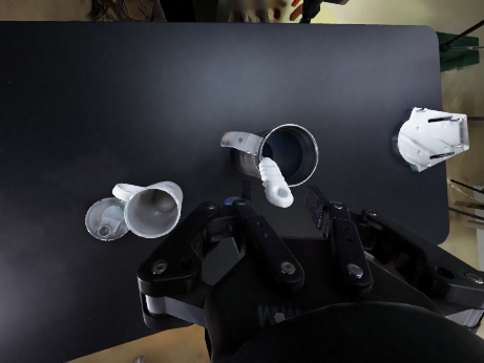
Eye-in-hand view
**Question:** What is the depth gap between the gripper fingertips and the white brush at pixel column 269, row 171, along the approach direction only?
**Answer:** ~0.9 inches.

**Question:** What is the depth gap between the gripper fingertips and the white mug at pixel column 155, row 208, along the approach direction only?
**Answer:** ~8.7 inches.

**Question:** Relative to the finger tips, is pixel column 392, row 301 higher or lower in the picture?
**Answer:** Lower.

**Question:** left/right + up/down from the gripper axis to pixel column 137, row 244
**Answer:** Left: 10.6 inches, down: 9.0 inches.

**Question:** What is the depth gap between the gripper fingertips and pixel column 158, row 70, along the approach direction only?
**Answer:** ~12.2 inches.

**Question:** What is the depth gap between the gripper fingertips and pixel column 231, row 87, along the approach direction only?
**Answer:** ~13.3 inches.

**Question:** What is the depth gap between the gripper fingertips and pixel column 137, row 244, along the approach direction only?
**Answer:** ~7.8 inches.

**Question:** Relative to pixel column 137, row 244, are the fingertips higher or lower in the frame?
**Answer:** Higher.

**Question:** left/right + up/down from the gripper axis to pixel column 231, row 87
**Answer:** Left: 2.5 inches, up: 4.1 inches.

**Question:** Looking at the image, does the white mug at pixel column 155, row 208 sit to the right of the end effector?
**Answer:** No.

